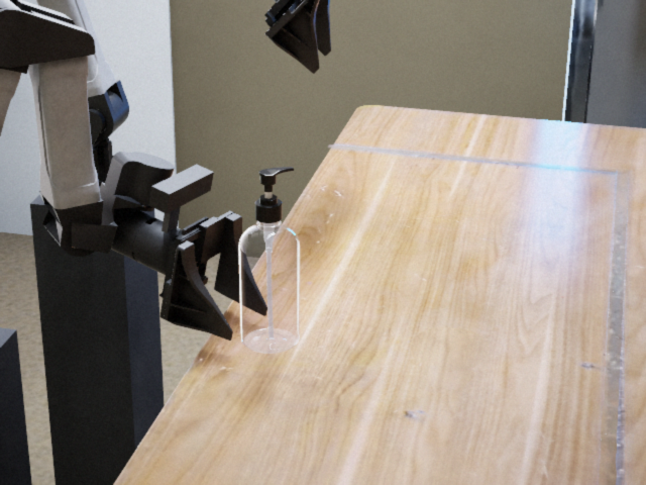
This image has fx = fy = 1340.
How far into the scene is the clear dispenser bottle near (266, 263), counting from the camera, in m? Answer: 1.50 m
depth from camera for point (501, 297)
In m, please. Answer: 1.69 m
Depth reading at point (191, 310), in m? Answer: 1.55 m
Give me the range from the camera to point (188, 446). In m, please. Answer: 1.38 m
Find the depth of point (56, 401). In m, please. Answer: 2.09 m
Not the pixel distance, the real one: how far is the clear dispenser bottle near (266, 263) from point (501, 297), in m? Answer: 0.35 m
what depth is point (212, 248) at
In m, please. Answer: 1.60 m
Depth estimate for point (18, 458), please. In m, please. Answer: 1.65 m
